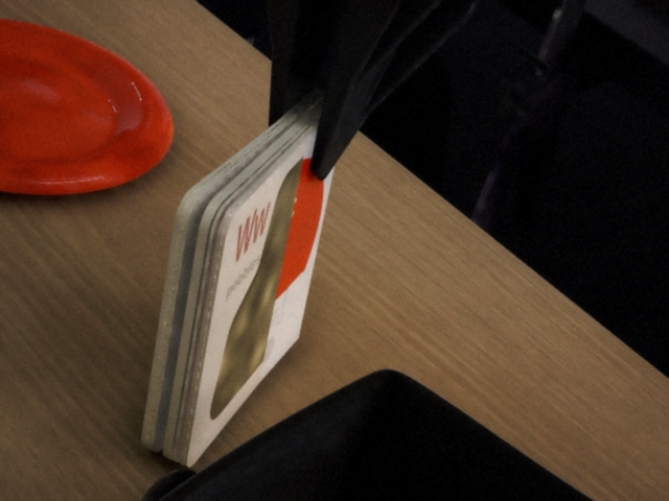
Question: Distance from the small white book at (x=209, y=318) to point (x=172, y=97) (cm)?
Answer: around 26.2 cm

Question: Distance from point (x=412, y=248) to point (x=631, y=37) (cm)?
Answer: around 23.9 cm

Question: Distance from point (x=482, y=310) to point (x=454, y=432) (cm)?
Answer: around 17.9 cm

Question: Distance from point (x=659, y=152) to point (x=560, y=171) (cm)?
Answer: around 19.5 cm

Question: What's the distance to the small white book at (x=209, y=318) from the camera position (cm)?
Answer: around 53.6 cm

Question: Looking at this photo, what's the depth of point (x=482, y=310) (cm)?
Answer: around 69.7 cm

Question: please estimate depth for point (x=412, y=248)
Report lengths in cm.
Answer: around 72.2 cm

